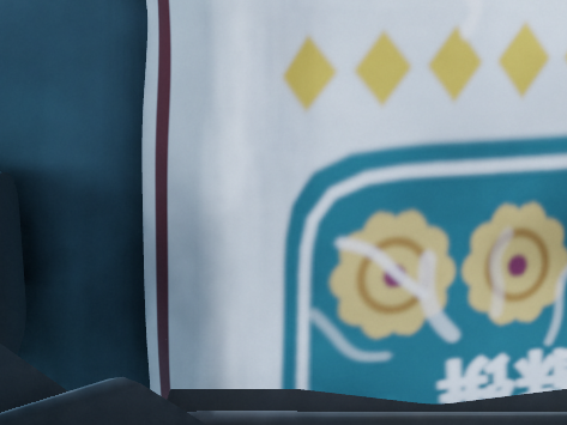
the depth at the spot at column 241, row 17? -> About 9.0 centimetres
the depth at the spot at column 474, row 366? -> About 11.3 centimetres
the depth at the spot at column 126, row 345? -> About 12.9 centimetres
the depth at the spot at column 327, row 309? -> About 10.4 centimetres
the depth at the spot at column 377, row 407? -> About 5.6 centimetres
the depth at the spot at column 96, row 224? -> About 12.4 centimetres
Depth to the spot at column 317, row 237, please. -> About 10.1 centimetres
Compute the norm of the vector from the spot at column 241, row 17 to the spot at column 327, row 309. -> About 3.2 centimetres
